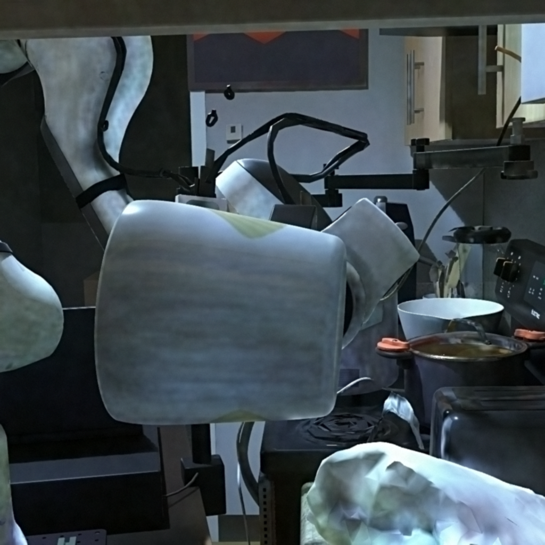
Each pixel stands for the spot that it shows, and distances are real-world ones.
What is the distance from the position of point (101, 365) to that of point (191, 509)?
1.051 metres

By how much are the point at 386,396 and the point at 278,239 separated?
147.1cm

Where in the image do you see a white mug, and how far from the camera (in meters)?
(183, 323), 0.356 meters

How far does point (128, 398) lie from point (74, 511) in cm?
98.4

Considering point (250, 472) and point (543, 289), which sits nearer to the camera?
point (250, 472)

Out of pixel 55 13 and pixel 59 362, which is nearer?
pixel 55 13

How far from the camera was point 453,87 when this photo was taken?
81.33 inches

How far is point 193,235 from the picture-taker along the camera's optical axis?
1.216ft

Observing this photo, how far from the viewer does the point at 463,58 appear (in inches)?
80.96

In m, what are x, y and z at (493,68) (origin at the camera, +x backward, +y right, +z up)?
(-1.293, 0.334, 0.309)

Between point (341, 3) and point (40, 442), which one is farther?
point (40, 442)

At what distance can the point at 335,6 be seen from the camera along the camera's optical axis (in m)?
0.254

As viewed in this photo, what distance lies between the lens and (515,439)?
1198 mm

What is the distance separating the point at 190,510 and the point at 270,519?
178 millimetres

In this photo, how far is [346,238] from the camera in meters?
0.630

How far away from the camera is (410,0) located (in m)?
0.253

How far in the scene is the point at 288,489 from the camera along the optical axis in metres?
1.459

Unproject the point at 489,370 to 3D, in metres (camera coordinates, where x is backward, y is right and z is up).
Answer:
(-1.492, 0.379, -0.171)
